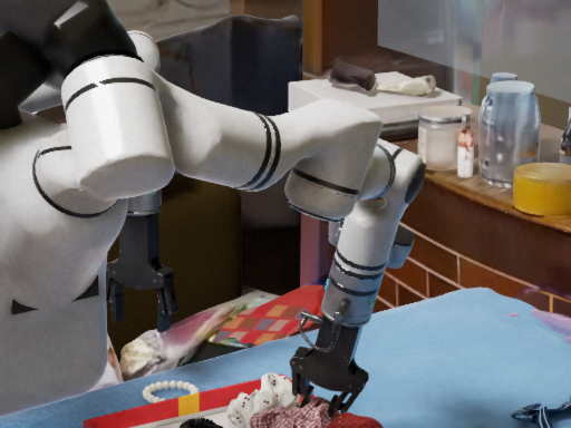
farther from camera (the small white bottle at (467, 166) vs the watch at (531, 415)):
the small white bottle
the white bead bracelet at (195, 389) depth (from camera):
2.23 metres
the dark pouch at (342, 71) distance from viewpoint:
3.14 metres
